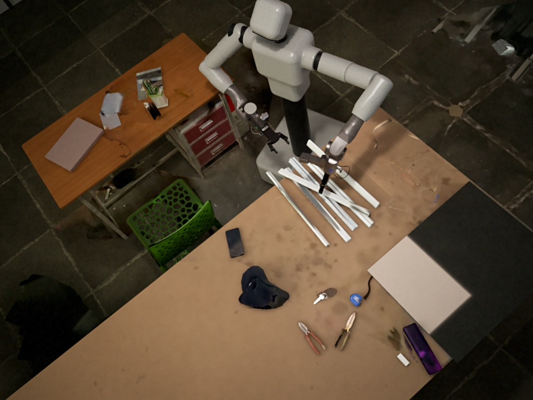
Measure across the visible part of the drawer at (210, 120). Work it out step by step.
Physical size ~ 29.5 cm
Opposite edges: (185, 139), (224, 110)
Apparent size = sqrt((224 - 185)**2 + (139 - 110)**2) = 49 px
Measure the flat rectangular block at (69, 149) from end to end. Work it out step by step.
Physical size ~ 30.3 cm
Opposite edges: (57, 165), (91, 123)
Apparent size = sqrt((91 - 57)**2 + (165 - 123)**2) = 54 px
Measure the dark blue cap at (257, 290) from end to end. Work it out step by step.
Physical size ~ 21.3 cm
Opposite edges: (242, 276), (275, 308)
Apparent size = sqrt((275 - 242)**2 + (308 - 276)**2) = 46 px
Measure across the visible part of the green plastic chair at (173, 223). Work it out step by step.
Physical size ~ 41.4 cm
Opposite edges: (144, 246), (202, 201)
Apparent size = sqrt((202 - 144)**2 + (246 - 201)**2) = 73 px
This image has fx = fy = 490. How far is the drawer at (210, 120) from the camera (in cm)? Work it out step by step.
Distance from the camera = focal length * physical size / apparent size = 490 * 29.5 / 49 = 295.0 cm
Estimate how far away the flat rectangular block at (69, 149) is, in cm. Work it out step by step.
Distance from the camera = focal length * physical size / apparent size = 490 * 30.3 / 54 = 274.9 cm
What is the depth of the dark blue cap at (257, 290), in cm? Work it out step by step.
Distance from the camera = focal length * physical size / apparent size = 490 * 21.3 / 46 = 226.9 cm
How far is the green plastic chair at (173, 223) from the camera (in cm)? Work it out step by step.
Distance from the camera = focal length * physical size / apparent size = 490 * 41.4 / 73 = 277.9 cm
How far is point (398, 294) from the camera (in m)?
2.13
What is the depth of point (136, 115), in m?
2.86
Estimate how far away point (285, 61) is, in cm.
221.2
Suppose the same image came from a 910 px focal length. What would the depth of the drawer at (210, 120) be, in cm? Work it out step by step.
Distance from the camera = focal length * physical size / apparent size = 910 * 29.5 / 49 = 547.9 cm
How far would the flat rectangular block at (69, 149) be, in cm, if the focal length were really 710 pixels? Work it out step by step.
Distance from the camera = focal length * physical size / apparent size = 710 * 30.3 / 54 = 398.4 cm
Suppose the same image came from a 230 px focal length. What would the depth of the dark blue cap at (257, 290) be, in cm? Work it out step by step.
Distance from the camera = focal length * physical size / apparent size = 230 * 21.3 / 46 = 106.5 cm
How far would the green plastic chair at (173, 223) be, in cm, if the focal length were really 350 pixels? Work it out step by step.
Distance from the camera = focal length * physical size / apparent size = 350 * 41.4 / 73 = 198.5 cm
